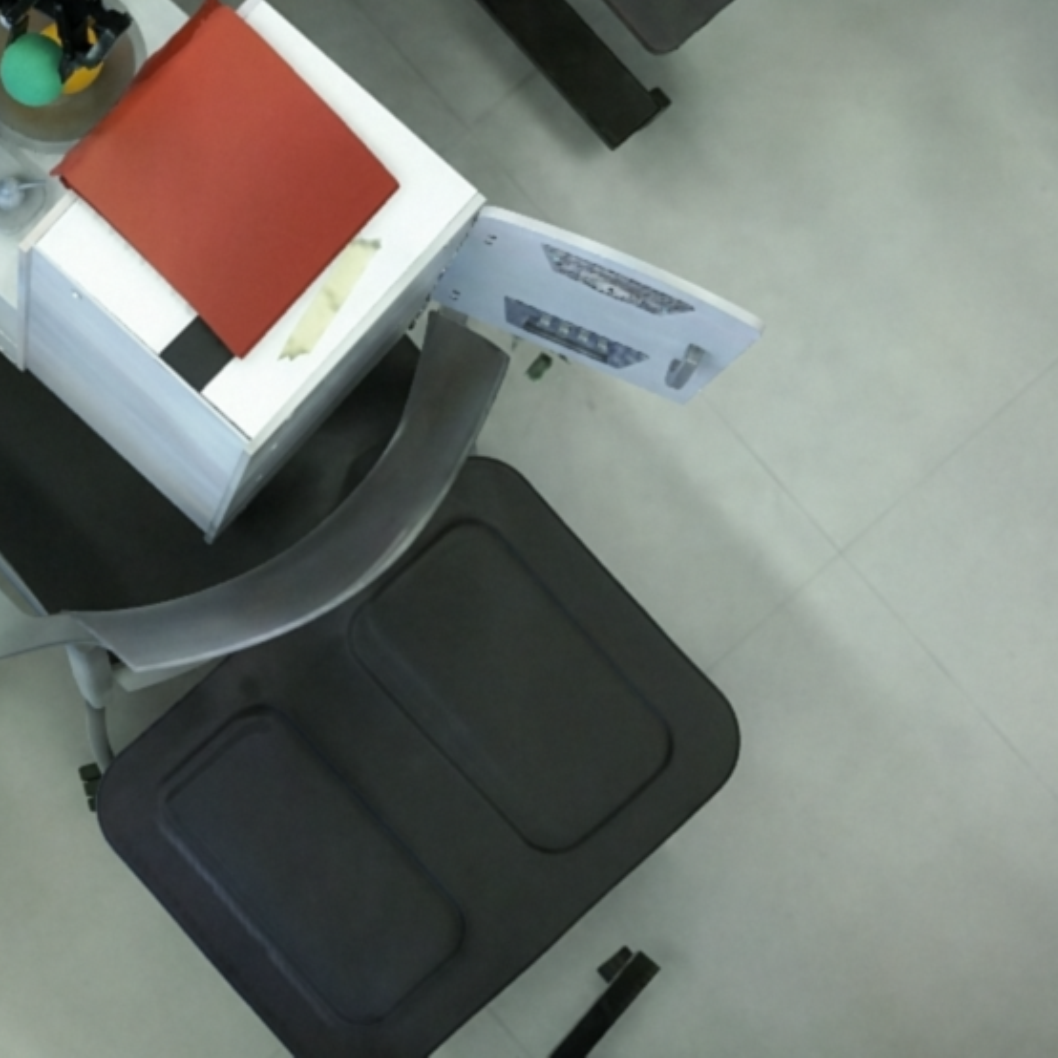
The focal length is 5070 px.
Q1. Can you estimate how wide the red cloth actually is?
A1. I'd put it at 0.22 metres.

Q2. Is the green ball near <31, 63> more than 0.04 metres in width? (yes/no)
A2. yes

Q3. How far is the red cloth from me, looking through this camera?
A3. 4.14 metres from the camera.

